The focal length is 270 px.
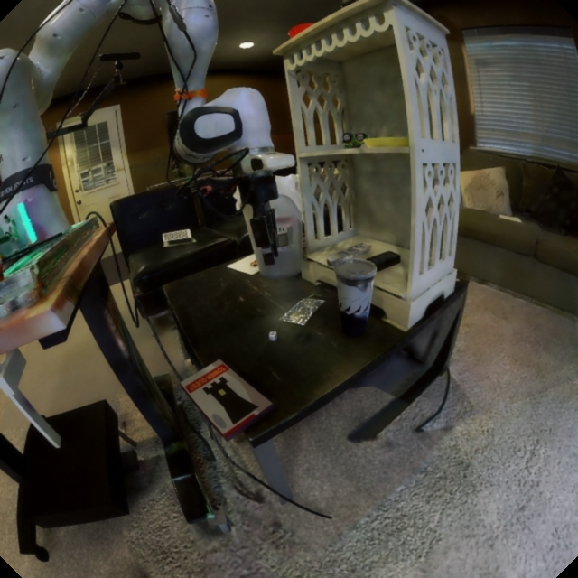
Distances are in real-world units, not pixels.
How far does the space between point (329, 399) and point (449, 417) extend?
0.567m

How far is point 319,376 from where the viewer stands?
0.503 metres

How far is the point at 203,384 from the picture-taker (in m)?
0.493

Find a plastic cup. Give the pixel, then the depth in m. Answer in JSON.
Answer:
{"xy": [353, 302], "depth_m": 0.544}

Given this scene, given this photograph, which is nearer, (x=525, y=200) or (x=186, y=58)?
(x=186, y=58)

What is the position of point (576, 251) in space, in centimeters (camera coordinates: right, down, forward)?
(153.0, -19.9, 84.5)

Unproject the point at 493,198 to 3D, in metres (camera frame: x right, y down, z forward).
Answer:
(1.449, -0.643, 1.463)

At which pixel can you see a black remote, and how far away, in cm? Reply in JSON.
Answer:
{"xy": [380, 258], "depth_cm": 69.9}

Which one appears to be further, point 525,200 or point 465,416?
point 525,200

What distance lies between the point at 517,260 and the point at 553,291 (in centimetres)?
28.8

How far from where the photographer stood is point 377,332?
59.6 cm

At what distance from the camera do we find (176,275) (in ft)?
4.424

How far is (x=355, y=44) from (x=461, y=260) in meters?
1.431

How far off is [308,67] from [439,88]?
408 mm

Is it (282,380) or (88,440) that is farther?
(88,440)

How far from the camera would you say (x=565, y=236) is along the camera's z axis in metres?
1.005

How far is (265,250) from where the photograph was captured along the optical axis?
1.678 ft

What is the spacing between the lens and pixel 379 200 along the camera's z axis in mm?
803

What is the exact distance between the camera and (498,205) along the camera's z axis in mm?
1453

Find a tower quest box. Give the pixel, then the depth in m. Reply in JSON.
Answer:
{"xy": [229, 402], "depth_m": 0.448}
